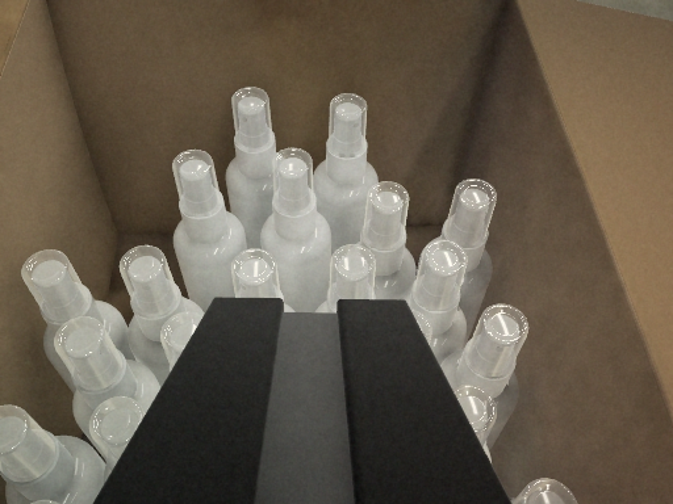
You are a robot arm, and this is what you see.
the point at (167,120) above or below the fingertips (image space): above
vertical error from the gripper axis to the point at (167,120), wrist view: up 0.4 in
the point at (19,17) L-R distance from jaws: left 5.2 in
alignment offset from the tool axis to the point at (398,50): right 1.8 in / up 1.9 in
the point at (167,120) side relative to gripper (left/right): left
